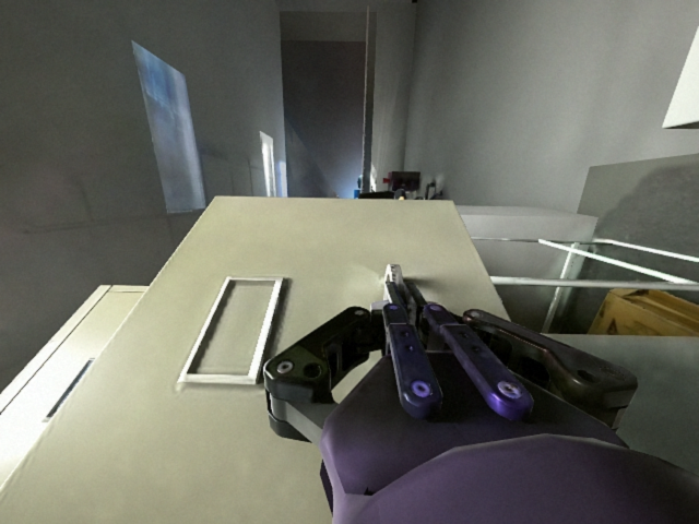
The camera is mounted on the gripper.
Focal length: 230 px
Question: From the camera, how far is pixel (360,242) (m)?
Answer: 0.238 metres

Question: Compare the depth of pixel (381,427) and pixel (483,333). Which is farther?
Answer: pixel (483,333)

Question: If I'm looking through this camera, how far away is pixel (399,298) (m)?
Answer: 0.139 metres

